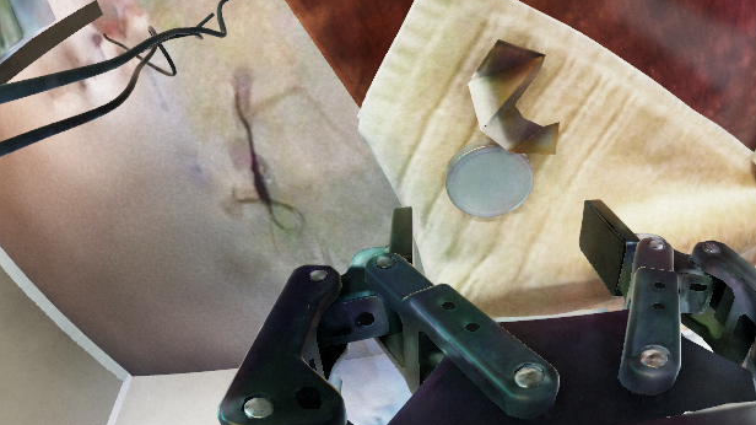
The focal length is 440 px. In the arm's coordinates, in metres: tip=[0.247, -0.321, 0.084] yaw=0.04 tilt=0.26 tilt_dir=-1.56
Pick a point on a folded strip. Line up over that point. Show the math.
Folded strip: pixel (516, 65)
Going straight down, the gripper lands at: (484, 167)
Error right in the picture ~ 0.011 m
Error up in the picture ~ 0.050 m
Picture right, in the arm's axes = (cos(yaw), sin(yaw)) = (cos(0.04), sin(0.04)) = (0.999, 0.040)
Picture up, in the arm's axes = (-sin(yaw), cos(yaw)) = (-0.040, 0.999)
Move = error right * picture right + error up * picture up = 0.011 * (0.999, 0.040) + 0.050 * (-0.040, 0.999) = (0.009, 0.050) m
Target = tip + move = (0.247, -0.321) + (0.009, 0.050) = (0.256, -0.271) m
Distance to move = sqrt(0.009**2 + 0.050**2) = 0.051 m
Lined up before the move (within 0.02 m)? 0.051 >= 0.02, so no
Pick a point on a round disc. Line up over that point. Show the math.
Round disc: pixel (489, 167)
Going straight down, the gripper lands at: (484, 167)
Error right in the picture ~ 0.002 m
Error up in the picture ~ 0.000 m
Picture right, in the arm's axes = (cos(yaw), sin(yaw)) = (cos(0.04), sin(0.04)) = (0.999, 0.040)
Picture up, in the arm's axes = (-sin(yaw), cos(yaw)) = (-0.040, 0.999)
Move = error right * picture right + error up * picture up = 0.002 * (0.999, 0.040) + 0.000 * (-0.040, 0.999) = (0.002, 0.000) m
Target = tip + move = (0.247, -0.321) + (0.002, 0.000) = (0.249, -0.321) m
Distance to move = sqrt(0.002**2 + 0.000**2) = 0.002 m
Lined up before the move (within 0.02 m)? 0.002 < 0.02, so yes
